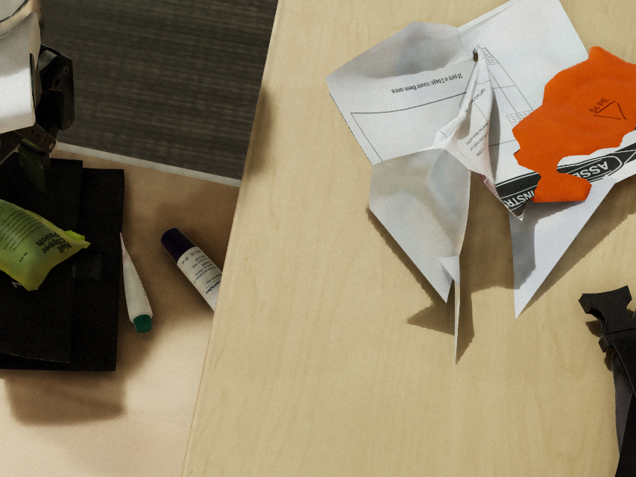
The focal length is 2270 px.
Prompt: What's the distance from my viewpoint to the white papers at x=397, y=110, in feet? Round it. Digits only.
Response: 5

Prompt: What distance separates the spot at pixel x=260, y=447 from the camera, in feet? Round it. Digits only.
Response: 5

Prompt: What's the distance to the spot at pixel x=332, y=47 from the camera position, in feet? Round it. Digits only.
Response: 5

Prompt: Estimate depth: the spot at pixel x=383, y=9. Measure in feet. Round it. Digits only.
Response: 5

